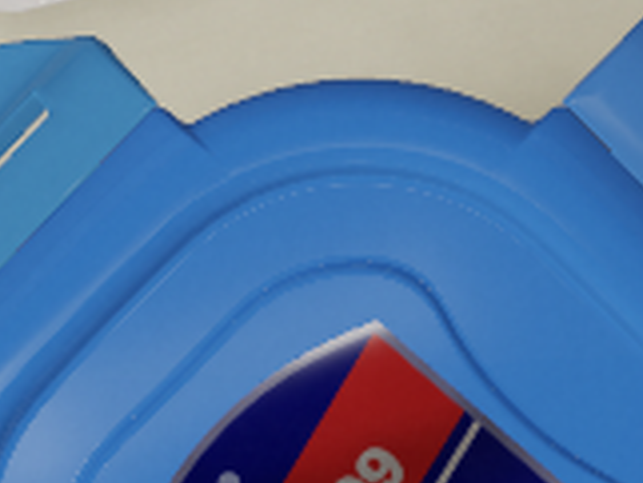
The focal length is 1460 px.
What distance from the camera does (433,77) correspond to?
40.9cm

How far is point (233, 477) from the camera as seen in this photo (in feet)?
0.433

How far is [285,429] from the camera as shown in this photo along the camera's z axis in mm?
132

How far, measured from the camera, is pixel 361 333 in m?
0.131

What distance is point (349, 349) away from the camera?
13.1cm

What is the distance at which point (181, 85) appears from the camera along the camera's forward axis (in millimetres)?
468

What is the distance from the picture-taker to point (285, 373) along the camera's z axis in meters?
0.131

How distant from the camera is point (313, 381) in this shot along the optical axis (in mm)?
131

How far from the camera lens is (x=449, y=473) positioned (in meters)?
0.132
